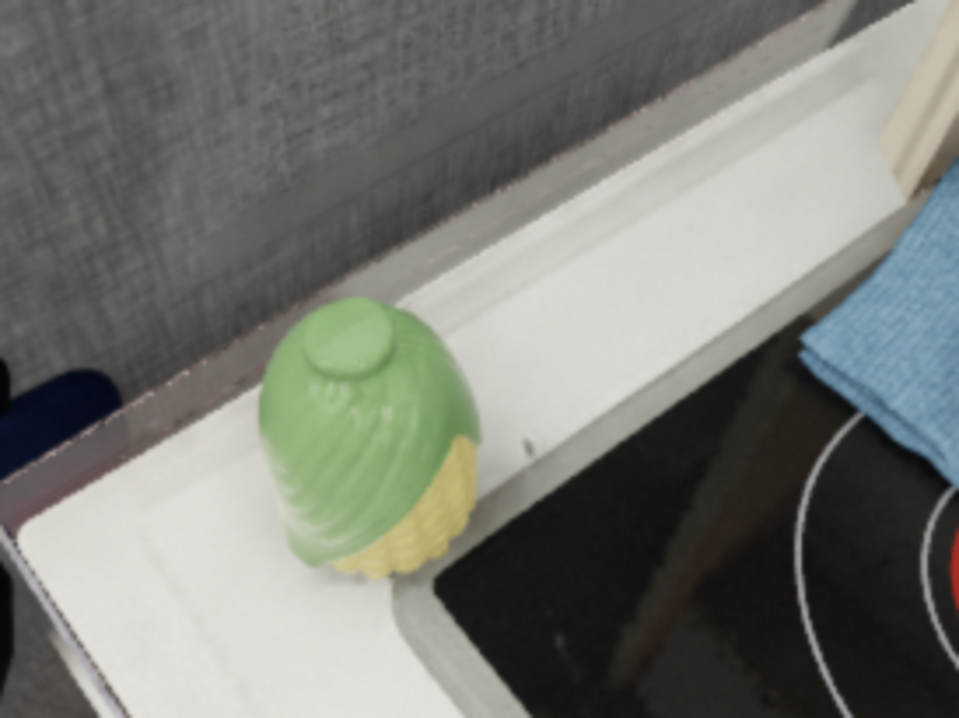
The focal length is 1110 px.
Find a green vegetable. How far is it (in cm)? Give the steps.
Location: (393, 439)
Edge pixels: (264, 465), (475, 408)
Size in the image = sqrt((475 - 264)^2 + (465 - 408)^2) = 219 px
Actual size: about 3.6 cm
Distance from the camera = focal length * actual size / size in the image = 1110 * 3.6 / 219 = 18.2 cm
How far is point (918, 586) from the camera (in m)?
0.20
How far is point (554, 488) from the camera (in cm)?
21.1
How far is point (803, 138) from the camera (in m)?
0.26
